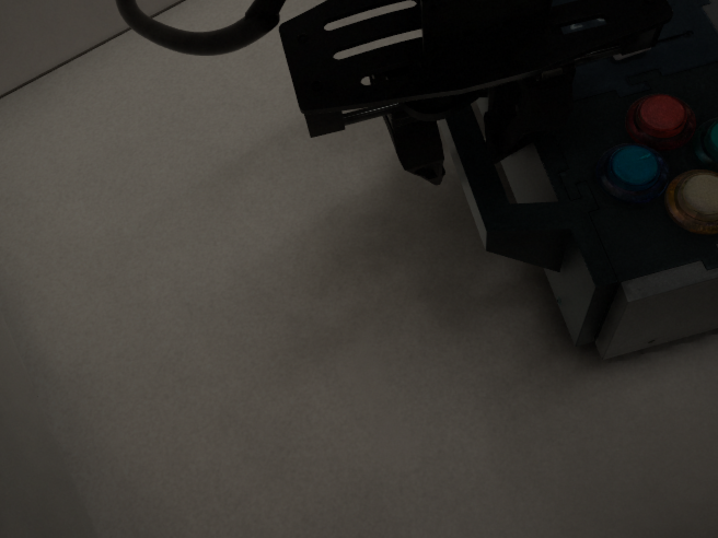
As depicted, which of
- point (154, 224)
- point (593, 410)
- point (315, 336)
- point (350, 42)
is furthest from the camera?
point (154, 224)

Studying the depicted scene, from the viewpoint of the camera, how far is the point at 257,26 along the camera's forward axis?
17.9 cm

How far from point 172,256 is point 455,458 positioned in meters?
0.211

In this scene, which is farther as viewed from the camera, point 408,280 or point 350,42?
point 408,280

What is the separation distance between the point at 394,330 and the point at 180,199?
16.7 centimetres

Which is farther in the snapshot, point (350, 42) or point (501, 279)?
point (501, 279)

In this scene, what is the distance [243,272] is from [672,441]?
25.6 cm

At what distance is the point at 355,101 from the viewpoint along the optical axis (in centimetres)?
28.0

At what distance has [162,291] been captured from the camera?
1.472ft

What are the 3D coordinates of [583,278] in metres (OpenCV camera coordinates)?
(0.103, 0.004, 0.336)

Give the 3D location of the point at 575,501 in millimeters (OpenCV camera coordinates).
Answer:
(107, 115, 364)

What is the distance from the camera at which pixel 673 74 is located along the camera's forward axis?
14.42 inches

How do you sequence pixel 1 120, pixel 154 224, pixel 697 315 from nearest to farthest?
pixel 697 315 → pixel 154 224 → pixel 1 120

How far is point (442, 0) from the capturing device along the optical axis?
0.257 metres

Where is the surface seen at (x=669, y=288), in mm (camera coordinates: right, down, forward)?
(135, 8, 317)

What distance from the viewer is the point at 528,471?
0.373 metres

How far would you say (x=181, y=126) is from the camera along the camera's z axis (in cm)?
50.5

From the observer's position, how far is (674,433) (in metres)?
0.372

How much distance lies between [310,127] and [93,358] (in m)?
0.220

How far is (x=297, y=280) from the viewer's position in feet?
1.444

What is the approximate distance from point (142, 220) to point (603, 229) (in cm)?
28.5

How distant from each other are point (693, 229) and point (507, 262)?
0.121 metres

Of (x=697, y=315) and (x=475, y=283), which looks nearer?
(x=697, y=315)
